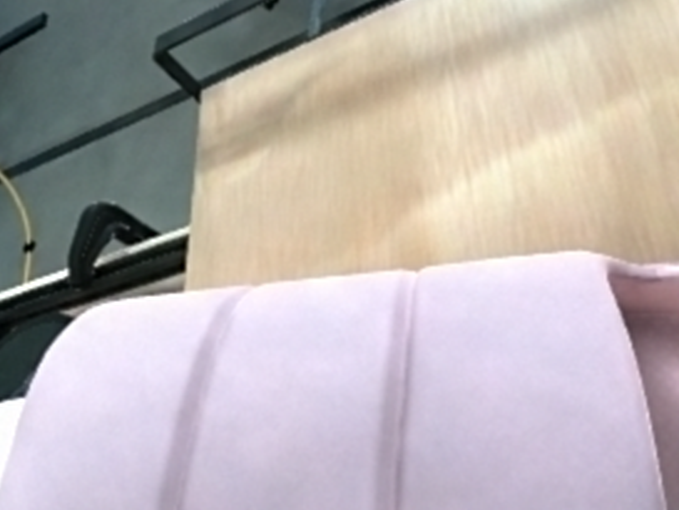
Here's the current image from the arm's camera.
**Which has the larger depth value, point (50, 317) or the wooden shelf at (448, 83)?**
point (50, 317)

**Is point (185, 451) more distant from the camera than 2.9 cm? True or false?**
True

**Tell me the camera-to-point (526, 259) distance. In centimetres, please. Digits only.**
7.9

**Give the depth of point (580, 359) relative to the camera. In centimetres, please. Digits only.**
6.1

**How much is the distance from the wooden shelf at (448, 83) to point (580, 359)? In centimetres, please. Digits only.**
17.9

